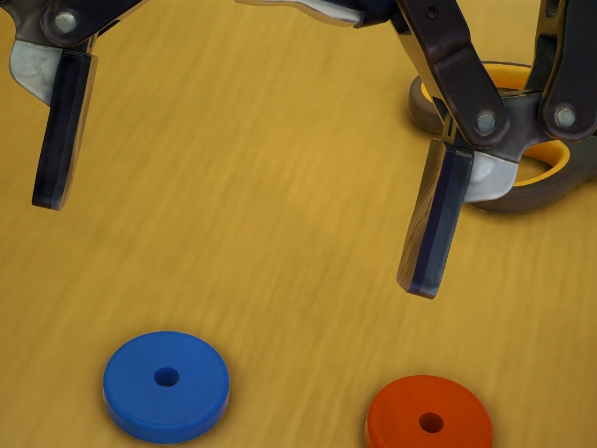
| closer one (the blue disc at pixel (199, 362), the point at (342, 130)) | blue disc at pixel (199, 362) |
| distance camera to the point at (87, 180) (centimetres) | 46.0 |
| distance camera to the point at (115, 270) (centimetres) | 43.1 |
